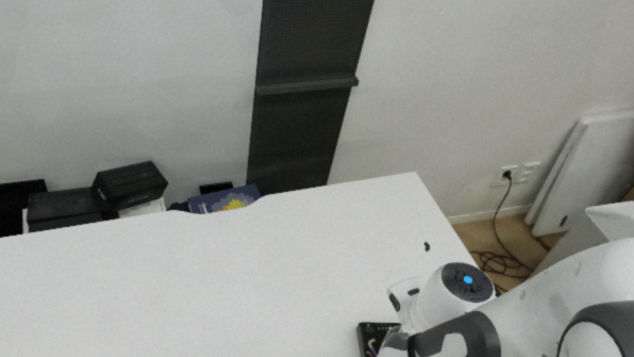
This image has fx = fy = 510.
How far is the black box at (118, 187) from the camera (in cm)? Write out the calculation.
Real span ≈ 21.2 cm
Endpoints: (94, 195), (162, 175)
Apparent span = sqrt((162 - 94)^2 + (195 - 175)^2) = 71 px
Depth = focal length * real span / apparent span = 510 * 21.2 / 71 = 152.3 cm
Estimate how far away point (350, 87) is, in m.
1.603
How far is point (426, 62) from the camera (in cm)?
161.0
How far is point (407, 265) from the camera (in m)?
1.296
